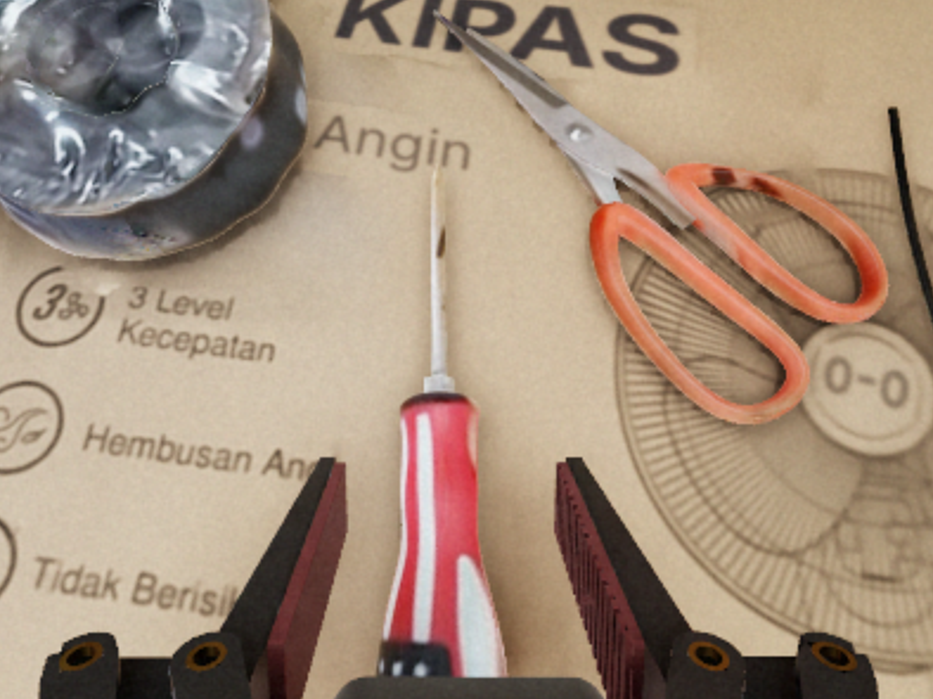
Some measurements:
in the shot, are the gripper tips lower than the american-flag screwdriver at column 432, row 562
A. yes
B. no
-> B. no
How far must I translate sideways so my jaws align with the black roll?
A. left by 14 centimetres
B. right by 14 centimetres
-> A. left by 14 centimetres
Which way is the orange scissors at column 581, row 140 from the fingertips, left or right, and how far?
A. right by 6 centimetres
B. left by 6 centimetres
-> A. right by 6 centimetres
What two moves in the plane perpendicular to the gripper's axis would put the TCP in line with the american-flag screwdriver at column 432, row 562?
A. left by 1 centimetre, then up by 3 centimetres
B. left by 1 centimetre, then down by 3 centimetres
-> B. left by 1 centimetre, then down by 3 centimetres
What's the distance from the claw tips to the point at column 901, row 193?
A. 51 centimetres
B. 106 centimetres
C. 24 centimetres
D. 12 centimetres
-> C. 24 centimetres
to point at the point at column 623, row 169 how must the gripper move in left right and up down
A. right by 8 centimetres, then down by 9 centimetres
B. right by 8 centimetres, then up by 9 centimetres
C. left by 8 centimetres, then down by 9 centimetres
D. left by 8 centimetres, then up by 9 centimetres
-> B. right by 8 centimetres, then up by 9 centimetres
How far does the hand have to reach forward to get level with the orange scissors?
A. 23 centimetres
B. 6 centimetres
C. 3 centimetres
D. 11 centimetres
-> D. 11 centimetres
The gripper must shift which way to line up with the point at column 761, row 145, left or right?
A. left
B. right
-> B. right
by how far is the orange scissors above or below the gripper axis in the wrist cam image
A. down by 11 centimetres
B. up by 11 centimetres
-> B. up by 11 centimetres
